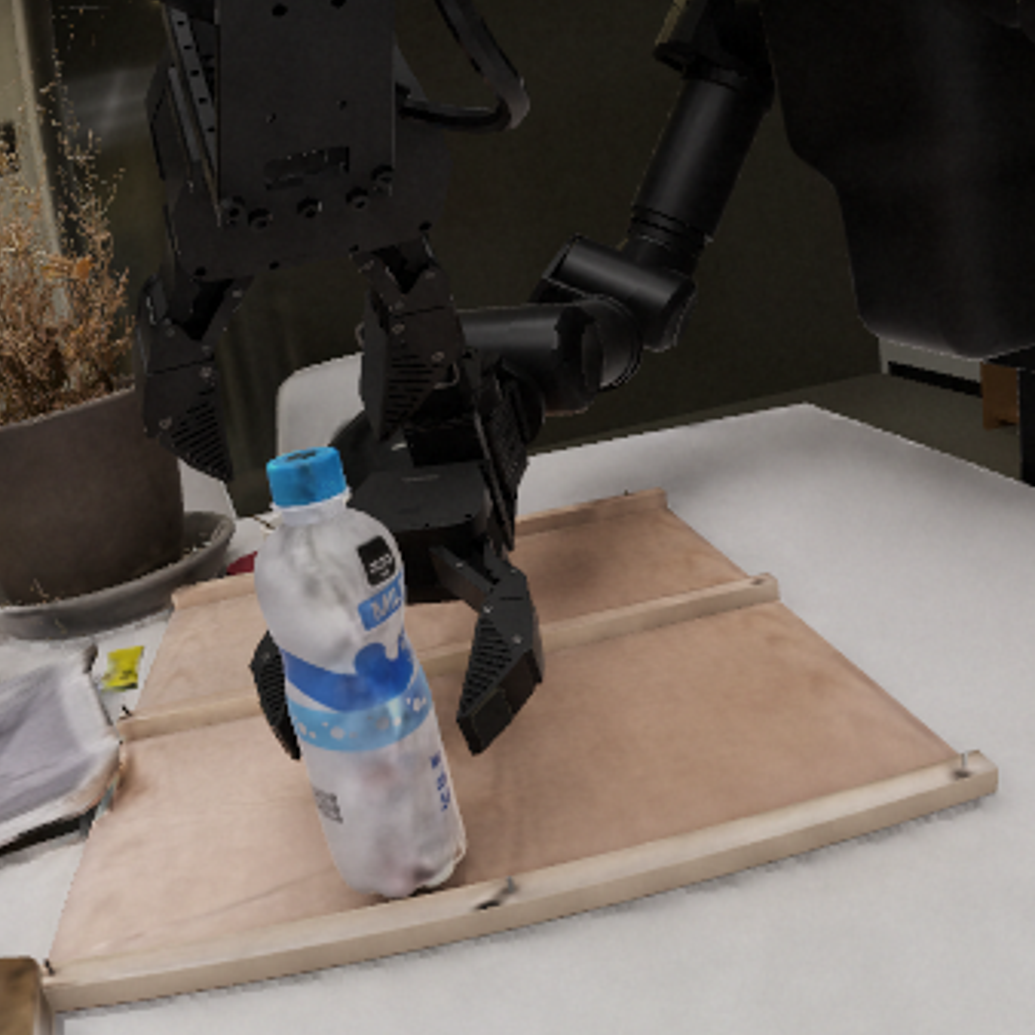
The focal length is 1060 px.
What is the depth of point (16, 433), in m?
0.820
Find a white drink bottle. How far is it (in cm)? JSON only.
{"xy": [375, 840], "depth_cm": 44.4}
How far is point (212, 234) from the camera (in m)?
0.269
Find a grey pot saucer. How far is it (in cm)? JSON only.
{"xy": [197, 540], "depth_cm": 106.6}
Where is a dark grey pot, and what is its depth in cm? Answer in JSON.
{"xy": [90, 470], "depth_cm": 85.8}
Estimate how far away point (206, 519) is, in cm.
106.5
